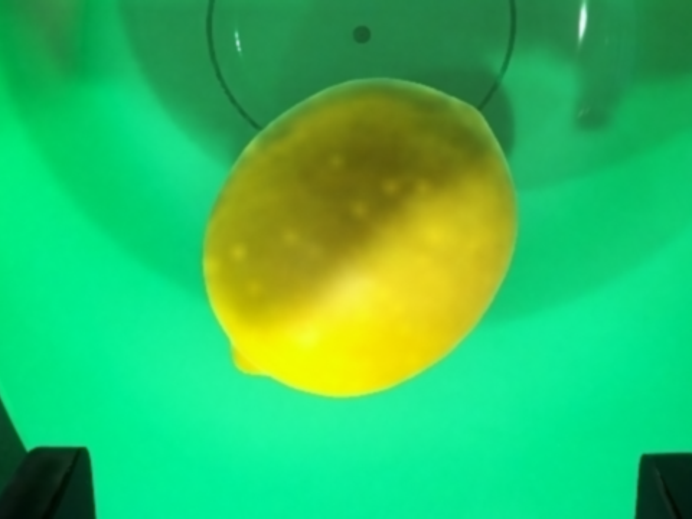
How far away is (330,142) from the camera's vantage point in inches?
6.94

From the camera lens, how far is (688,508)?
0.362ft

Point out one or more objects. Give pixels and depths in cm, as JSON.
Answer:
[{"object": "yellow lemon", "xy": [385, 248], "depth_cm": 17.2}]

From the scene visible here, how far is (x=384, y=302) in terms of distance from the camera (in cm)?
17.4

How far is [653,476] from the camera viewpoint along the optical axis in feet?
0.384

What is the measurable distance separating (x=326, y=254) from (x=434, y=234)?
18 millimetres

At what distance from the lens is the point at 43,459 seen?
120 mm

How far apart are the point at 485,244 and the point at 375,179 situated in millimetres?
23

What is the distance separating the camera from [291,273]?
174 mm

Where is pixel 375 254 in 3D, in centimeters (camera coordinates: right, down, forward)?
(0.5, -0.1, 17.2)

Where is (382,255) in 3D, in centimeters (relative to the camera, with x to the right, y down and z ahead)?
(0.6, -0.1, 17.2)

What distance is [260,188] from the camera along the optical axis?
0.179 m

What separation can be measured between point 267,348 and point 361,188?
0.033 meters

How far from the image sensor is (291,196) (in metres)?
0.175
